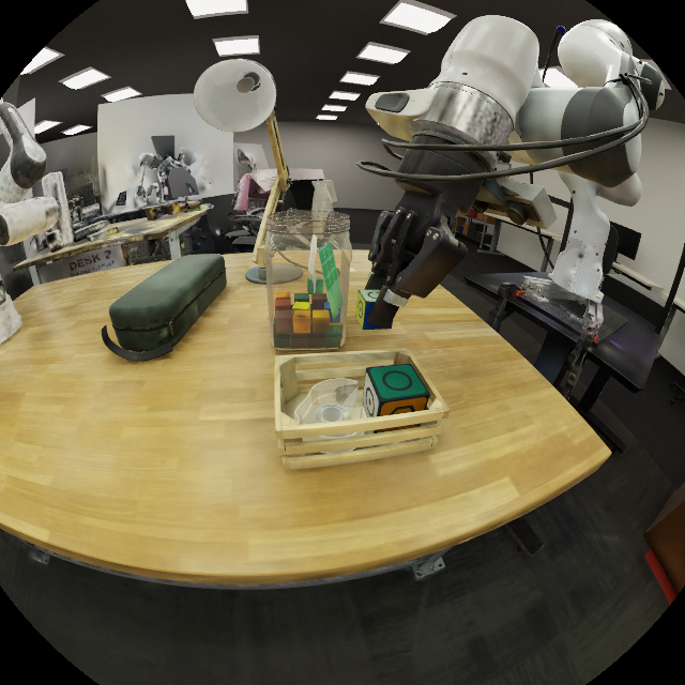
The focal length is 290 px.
Which object has the greater depth, the wooden box @ (303, 451) or the desk lamp @ (225, 91)? The desk lamp.
Which lies at the greater depth: the clear plastic jar @ (300, 315) or the spot at (516, 581)? The spot at (516, 581).
checking depth order, the cube @ (362, 316) or the dark green case @ (176, 299) nearer the camera? The cube.
How far away does the spot at (134, 389) sit from the point where this was shot? Approximately 32.5 cm.
From this vantage point, how far off is the spot at (399, 280)? Approximately 22.3 cm.
Checking: how far is the spot at (404, 587) from my camera right now? Approximately 64.6 cm.
